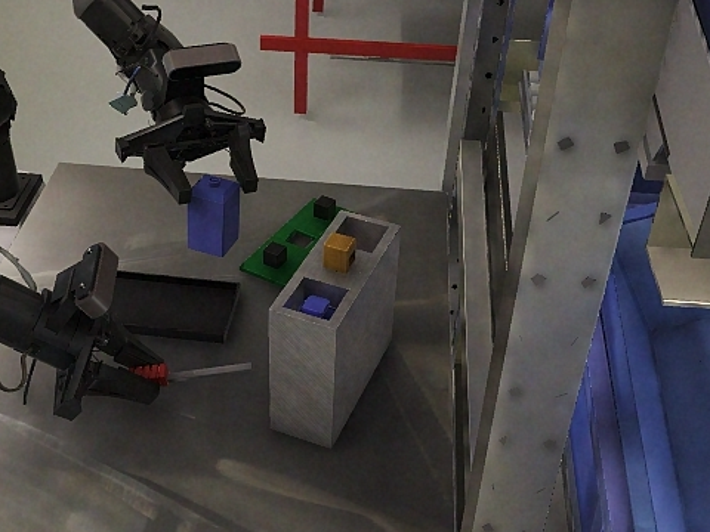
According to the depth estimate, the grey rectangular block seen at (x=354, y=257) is 94 cm from the camera.
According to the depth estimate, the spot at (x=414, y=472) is 95 cm from the camera.
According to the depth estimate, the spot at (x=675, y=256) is 53 cm from the camera.
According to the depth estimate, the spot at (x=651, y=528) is 70 cm from the camera.
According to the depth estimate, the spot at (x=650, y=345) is 99 cm from the camera.
